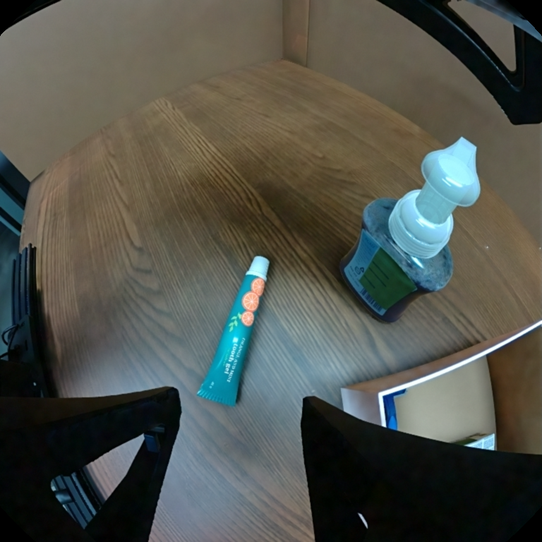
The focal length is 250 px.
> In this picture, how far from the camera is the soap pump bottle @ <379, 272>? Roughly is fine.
about 0.18m
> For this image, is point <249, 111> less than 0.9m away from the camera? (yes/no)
yes
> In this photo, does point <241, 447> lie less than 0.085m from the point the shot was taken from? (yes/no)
no
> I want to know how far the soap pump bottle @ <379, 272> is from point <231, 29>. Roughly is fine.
about 0.68m
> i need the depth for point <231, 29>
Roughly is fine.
about 0.41m
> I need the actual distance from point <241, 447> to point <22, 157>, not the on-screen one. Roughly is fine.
about 0.76m
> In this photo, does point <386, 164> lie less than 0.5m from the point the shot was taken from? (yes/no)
yes
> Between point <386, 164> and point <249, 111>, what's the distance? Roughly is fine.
about 0.27m
